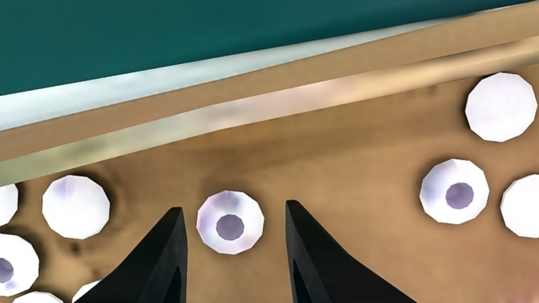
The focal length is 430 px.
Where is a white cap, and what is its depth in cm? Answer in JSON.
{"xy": [86, 198], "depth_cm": 11.9}
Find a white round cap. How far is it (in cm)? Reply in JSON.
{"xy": [231, 229], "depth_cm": 12.6}
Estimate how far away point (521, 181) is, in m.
0.122
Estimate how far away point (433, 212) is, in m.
0.120
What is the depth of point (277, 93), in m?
0.074
